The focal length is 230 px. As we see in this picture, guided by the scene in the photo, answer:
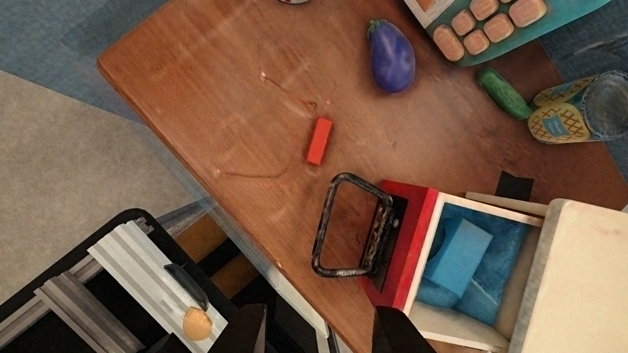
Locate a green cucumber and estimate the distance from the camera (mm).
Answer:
[515,101], 248 mm

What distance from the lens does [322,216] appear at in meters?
0.21

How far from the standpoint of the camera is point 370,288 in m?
0.22

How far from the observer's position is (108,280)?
10.27 inches

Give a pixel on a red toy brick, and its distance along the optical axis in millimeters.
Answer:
[317,145], 235 millimeters

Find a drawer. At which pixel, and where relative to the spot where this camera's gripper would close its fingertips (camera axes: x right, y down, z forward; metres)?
(395, 210), offset (0.071, -0.035, 0.103)

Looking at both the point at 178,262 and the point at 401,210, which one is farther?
the point at 178,262

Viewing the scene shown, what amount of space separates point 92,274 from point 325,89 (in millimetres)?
314

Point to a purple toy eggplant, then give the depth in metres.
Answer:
(386, 37), 0.216 metres

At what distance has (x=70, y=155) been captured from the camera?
82.9 centimetres

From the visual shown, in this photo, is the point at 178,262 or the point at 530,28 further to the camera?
the point at 178,262

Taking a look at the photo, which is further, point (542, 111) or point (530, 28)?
point (542, 111)

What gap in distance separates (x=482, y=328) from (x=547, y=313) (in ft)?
0.18

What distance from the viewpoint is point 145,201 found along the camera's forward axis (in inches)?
34.07

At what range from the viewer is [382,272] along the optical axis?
7.89 inches

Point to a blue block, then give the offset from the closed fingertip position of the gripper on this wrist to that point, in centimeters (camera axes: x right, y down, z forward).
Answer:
[462, 239], offset (12.3, -1.2, 8.8)

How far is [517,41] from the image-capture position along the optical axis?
182 mm

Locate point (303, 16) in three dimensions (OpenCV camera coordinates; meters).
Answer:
(-0.010, -0.165, 0.236)

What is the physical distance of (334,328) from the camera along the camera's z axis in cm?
26.4

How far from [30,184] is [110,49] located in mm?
1030

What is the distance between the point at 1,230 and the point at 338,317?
1286 millimetres

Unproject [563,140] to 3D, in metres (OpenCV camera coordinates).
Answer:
(0.271, -0.040, 0.248)
